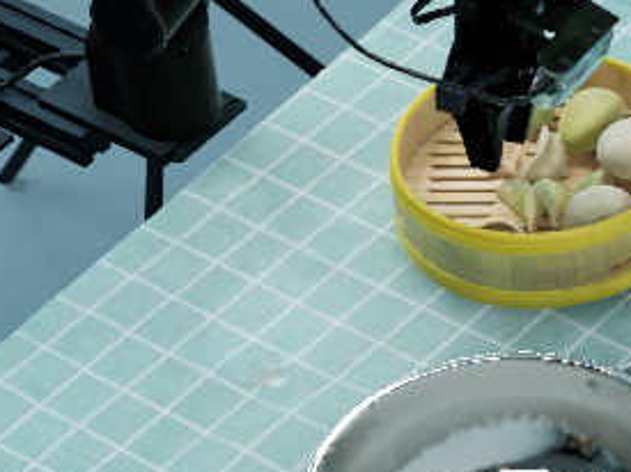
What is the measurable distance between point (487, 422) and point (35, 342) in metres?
0.359

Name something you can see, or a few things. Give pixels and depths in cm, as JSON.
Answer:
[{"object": "green round bun", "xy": [577, 122], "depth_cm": 402.4}]

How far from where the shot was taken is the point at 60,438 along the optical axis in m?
3.910

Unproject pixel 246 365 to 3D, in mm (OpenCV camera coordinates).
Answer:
(-49, 92, 3948)

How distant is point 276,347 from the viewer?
396.2 cm

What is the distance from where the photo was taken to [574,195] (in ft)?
13.150

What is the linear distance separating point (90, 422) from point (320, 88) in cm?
39.3

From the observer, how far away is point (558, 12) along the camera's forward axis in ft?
12.627

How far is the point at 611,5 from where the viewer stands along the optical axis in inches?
166.23

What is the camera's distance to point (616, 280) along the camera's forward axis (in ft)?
12.987

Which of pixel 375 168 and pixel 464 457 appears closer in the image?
pixel 464 457

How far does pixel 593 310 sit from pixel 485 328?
7.8cm

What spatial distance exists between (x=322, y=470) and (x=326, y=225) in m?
0.346

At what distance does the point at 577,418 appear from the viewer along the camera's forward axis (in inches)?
150.53

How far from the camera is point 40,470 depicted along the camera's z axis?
3887 millimetres

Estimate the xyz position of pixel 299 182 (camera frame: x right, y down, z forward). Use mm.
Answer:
(-12, -40, 4100)
